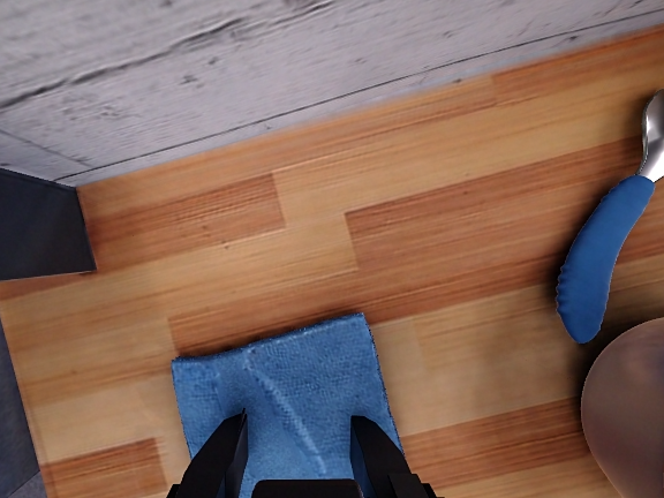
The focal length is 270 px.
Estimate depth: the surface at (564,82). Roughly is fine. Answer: 16 centimeters.
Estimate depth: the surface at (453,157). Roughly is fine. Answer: 15 centimeters.
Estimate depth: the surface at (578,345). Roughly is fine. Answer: 16 centimeters.
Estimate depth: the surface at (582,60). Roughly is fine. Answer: 16 centimeters.
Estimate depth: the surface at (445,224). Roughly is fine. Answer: 15 centimeters.
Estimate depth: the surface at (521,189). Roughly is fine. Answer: 15 centimeters.
